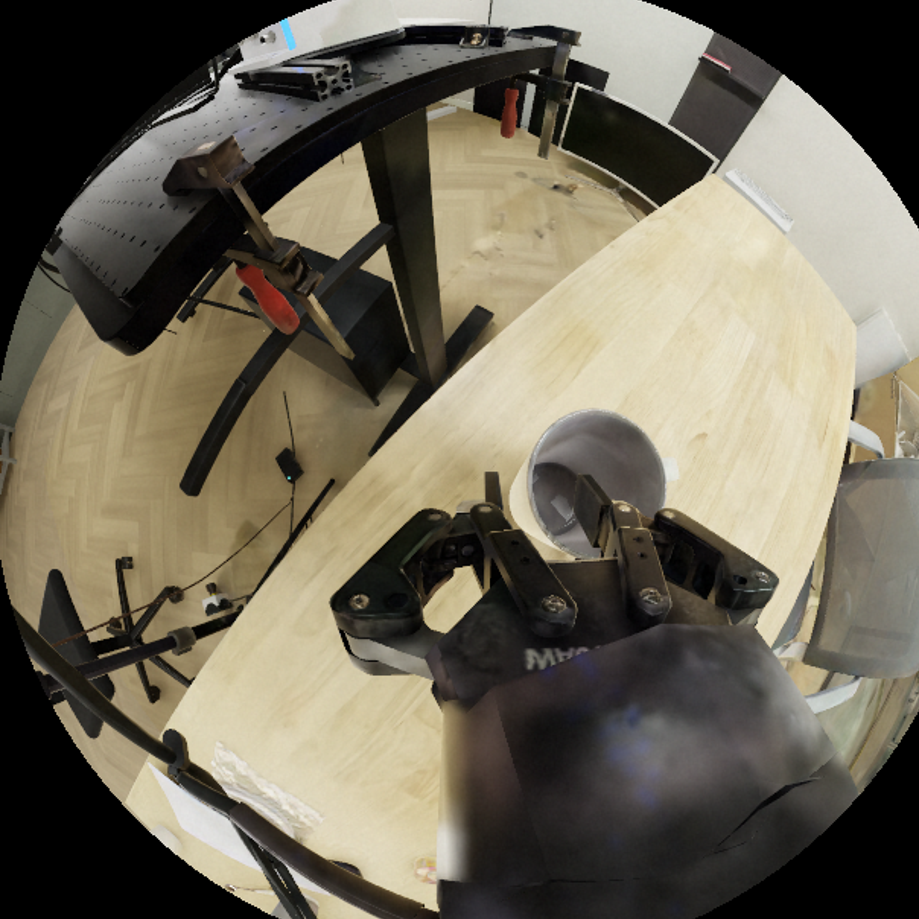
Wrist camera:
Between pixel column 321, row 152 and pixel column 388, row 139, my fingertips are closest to pixel column 321, row 152.
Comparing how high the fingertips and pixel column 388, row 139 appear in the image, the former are lower.
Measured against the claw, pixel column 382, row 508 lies left.
